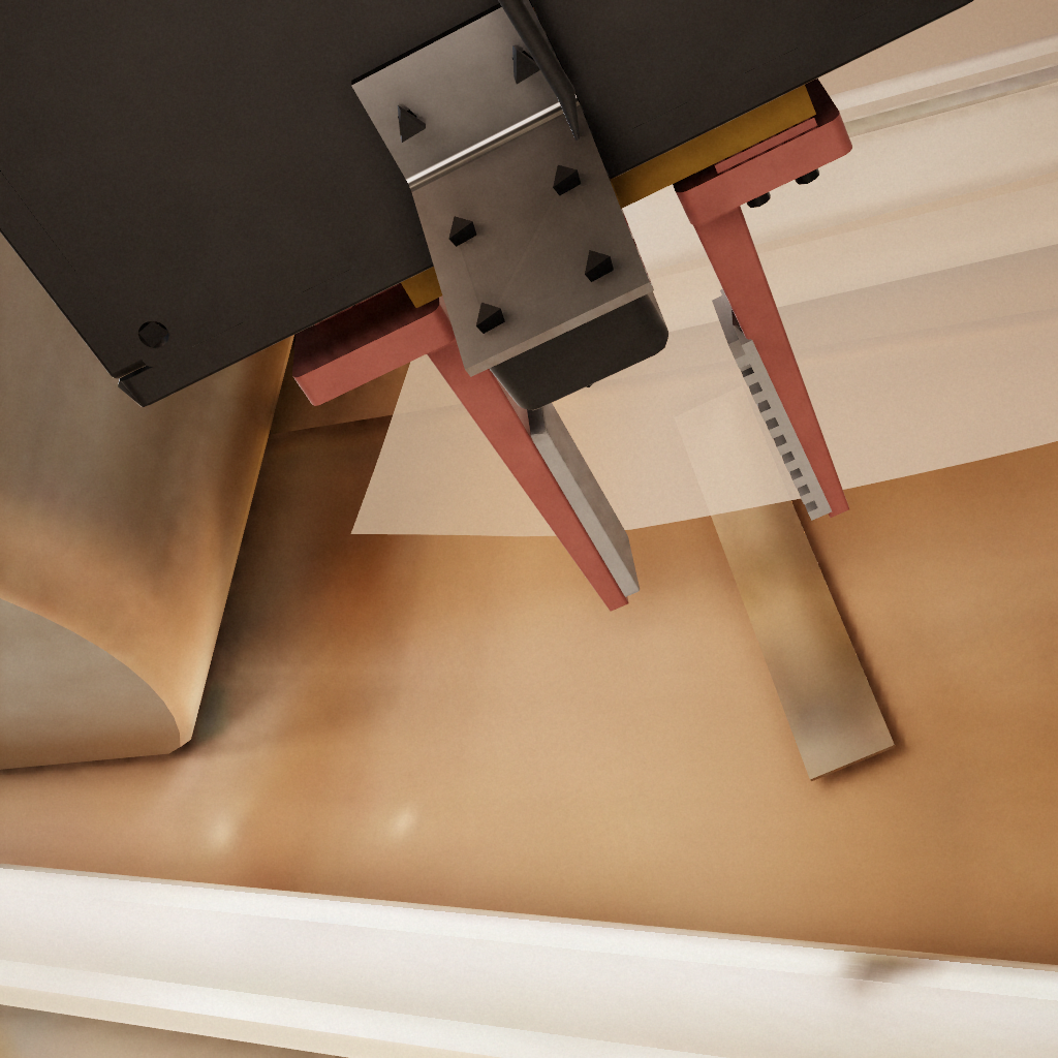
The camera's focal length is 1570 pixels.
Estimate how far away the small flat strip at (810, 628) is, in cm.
32.9
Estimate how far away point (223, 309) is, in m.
0.24
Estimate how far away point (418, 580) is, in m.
0.39
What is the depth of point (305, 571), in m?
0.41
